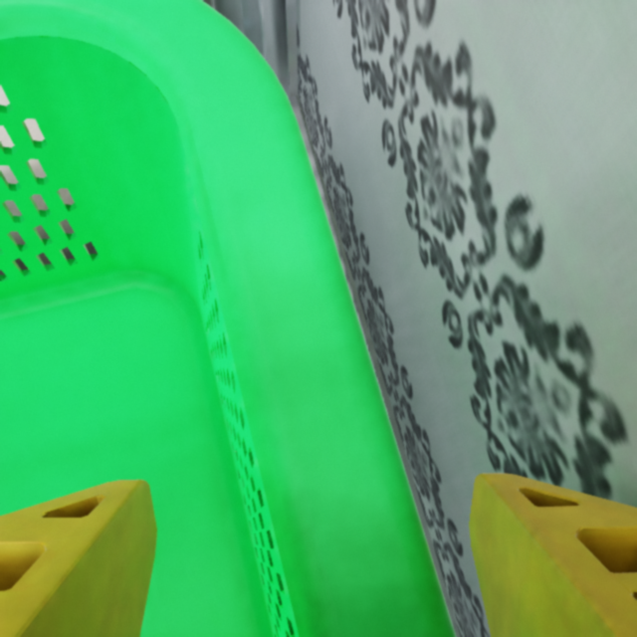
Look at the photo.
Query: Find the distance between the point at x=412, y=439 and the camera.
Result: around 10.0 inches
Query: what is distance of the point at x=485, y=304 to the camera
Result: around 5.4 inches
Query: Which is at less depth: the point at x=260, y=187 or the point at x=66, y=150?
Result: the point at x=260, y=187
Query: Is the point at x=417, y=449 in excess of 4.5 inches from the lens? (yes/no)
Result: yes
Query: Say which is nearer to the lens: the point at x=28, y=153 or the point at x=150, y=445.
Result: the point at x=28, y=153
Query: Based on this photo, what's the distance between the point at x=485, y=304 and the point at x=417, y=449?
Result: around 4.9 inches
Query: Please determine how far apart the point at x=412, y=439 and the point at x=28, y=153 are.
Result: around 7.0 inches
Query: distance from the point at x=150, y=445 to the point at x=66, y=150?
Result: around 3.6 inches
